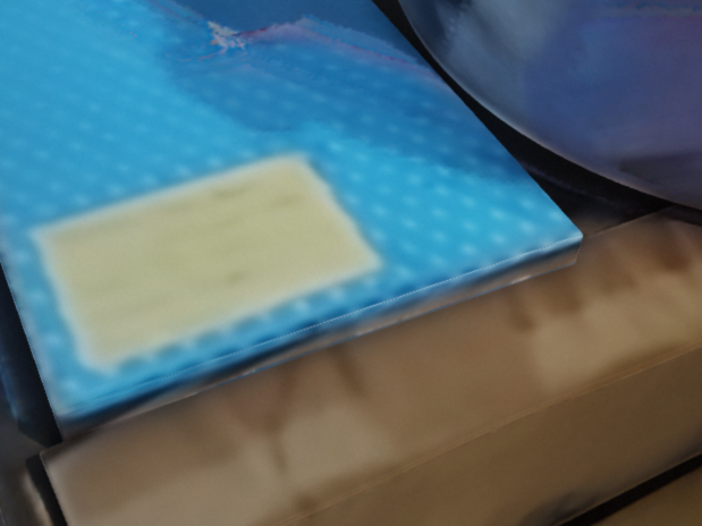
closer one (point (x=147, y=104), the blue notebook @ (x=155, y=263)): The blue notebook @ (x=155, y=263)
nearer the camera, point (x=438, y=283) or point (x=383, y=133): Point (x=438, y=283)
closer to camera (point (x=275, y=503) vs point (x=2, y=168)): Point (x=275, y=503)
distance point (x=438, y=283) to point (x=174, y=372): 0.080 m
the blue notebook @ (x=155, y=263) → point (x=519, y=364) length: 0.112 m
